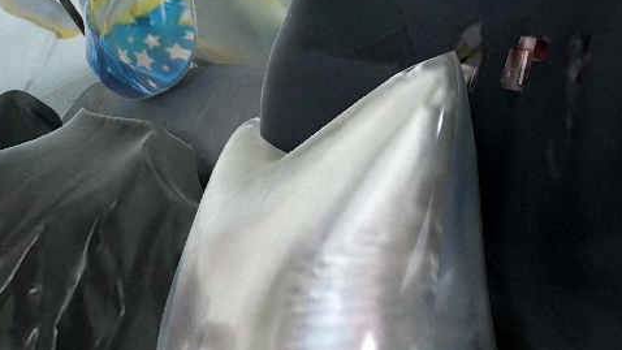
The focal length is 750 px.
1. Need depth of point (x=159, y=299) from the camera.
about 39.0 centimetres
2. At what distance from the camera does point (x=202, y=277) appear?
about 20.9 centimetres
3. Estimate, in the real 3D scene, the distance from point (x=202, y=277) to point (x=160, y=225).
about 21.9 centimetres
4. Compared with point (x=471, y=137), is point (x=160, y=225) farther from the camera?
yes
